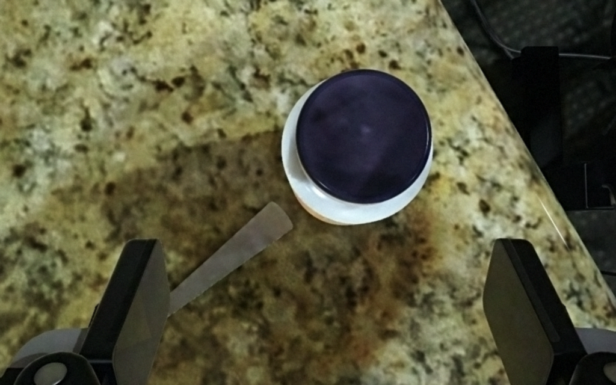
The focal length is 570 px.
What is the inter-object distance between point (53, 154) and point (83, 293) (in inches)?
2.66

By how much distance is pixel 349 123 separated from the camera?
0.164 metres

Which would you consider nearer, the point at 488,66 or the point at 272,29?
the point at 272,29

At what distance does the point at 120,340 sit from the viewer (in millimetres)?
102

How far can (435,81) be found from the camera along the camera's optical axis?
0.892 ft

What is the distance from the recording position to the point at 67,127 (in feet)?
0.889

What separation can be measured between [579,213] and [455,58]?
1103mm

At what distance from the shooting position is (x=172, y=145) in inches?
10.64

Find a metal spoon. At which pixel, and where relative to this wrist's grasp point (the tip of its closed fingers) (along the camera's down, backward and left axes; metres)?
(249,235), offset (0.007, -0.120, 0.032)

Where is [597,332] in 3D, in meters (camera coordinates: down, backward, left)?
(0.026, -0.107, -0.054)

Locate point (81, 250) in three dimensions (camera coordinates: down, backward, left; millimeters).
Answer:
(27, -267, 106)

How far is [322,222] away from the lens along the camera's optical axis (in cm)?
26.8

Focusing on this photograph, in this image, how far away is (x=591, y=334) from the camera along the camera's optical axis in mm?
106

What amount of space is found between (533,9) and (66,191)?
1243 mm

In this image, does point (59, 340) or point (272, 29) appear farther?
point (272, 29)

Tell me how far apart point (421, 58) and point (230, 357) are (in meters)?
0.168

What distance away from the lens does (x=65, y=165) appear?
0.270 meters

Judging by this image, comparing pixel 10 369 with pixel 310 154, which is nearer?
pixel 10 369
